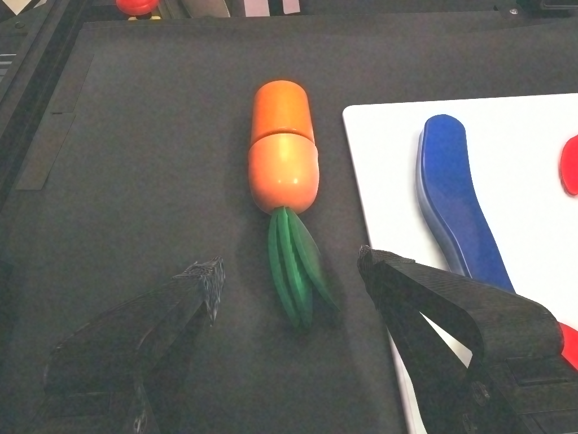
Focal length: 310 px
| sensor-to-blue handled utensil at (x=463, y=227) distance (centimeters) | 15.7 |
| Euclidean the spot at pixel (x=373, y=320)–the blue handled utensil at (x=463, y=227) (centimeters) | 6.5 |
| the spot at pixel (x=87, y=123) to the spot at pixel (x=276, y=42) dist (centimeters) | 16.0 |
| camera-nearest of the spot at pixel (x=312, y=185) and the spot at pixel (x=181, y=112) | spot at pixel (x=312, y=185) |
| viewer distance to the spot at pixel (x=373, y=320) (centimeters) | 15.6 |
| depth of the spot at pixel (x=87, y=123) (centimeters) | 21.9 |
